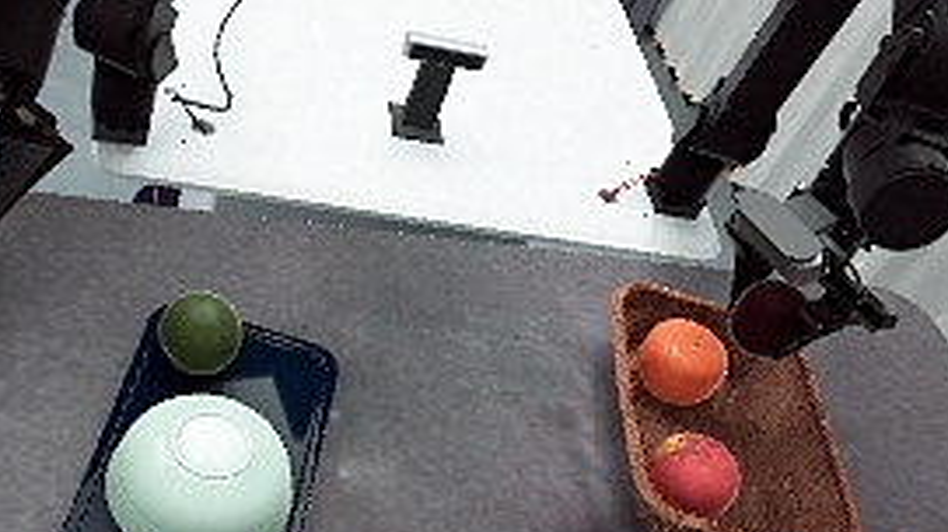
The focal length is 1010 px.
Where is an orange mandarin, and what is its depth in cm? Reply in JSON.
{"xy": [701, 362], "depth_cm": 90.0}
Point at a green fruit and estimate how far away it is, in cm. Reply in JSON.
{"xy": [208, 316], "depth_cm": 78.0}
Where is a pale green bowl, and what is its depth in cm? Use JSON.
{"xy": [180, 470], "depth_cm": 68.9}
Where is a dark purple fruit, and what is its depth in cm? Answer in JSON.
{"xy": [757, 334], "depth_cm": 83.7}
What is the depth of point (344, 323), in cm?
91.5
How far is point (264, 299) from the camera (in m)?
0.91
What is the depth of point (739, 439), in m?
0.94
